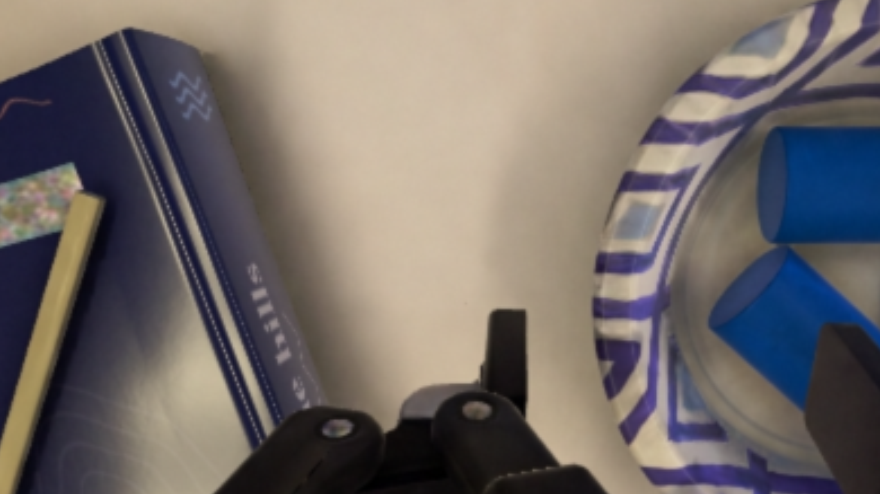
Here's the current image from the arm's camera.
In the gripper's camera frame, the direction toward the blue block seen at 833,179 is up.
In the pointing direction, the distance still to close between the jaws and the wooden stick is 27 millimetres.
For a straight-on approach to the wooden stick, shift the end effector 143 millimetres to the left and 25 millimetres down.
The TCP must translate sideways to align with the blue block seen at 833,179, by 46 millimetres to the right.
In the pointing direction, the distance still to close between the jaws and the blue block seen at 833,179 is 56 millimetres.
